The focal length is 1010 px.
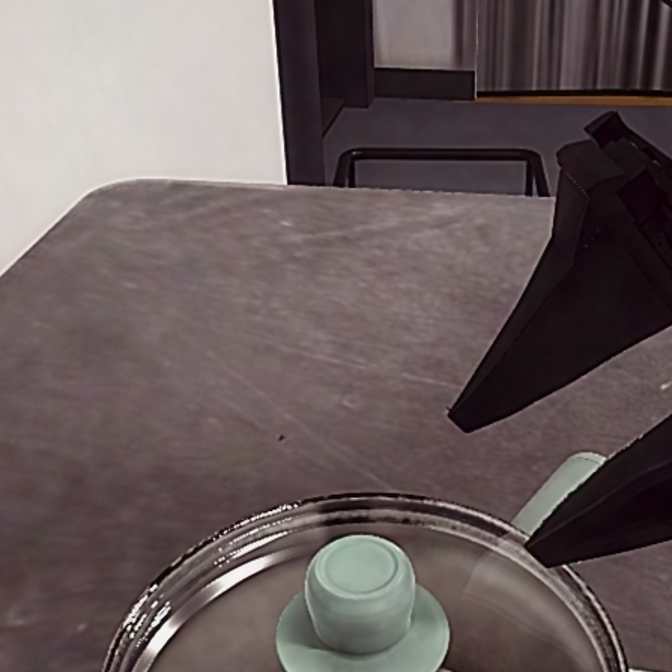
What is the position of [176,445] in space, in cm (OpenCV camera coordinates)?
(-9.9, 6.9, 63.7)

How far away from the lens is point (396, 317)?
29.83 inches

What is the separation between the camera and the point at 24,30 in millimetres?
869

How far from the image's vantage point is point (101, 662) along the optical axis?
49.4 centimetres

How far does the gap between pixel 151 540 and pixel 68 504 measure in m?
0.063

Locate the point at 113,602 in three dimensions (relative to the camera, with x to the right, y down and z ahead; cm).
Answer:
(-11.4, 13.8, 52.7)

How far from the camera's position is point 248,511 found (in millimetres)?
581

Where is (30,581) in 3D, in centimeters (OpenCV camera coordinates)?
(-16.1, 13.0, 54.3)

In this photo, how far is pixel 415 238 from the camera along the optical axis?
87.0 centimetres

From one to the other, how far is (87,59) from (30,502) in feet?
1.733

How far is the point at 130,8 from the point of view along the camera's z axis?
1.060m

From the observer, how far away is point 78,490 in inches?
23.82

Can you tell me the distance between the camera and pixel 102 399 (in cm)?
68.5

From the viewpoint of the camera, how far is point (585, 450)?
612 mm
